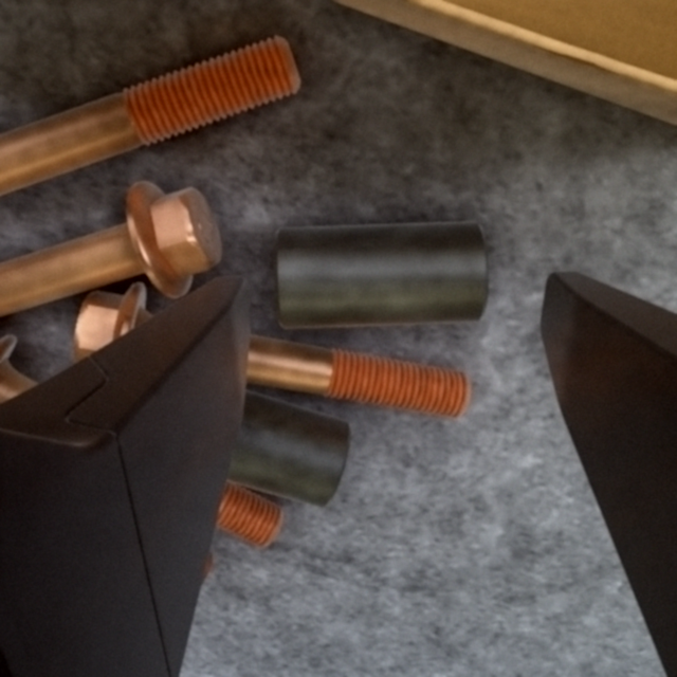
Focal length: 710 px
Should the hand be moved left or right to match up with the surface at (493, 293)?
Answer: right
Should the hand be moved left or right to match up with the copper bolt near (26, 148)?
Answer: left
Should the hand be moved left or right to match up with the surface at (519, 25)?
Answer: right
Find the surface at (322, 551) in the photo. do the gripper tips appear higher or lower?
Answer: higher
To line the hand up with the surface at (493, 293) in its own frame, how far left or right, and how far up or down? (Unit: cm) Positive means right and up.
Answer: [2.2, -1.1]
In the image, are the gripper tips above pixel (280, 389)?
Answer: yes
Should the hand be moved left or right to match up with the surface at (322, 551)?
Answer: left
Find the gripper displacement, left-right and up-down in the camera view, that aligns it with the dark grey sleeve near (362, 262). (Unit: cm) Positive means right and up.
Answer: [-0.5, 0.3]
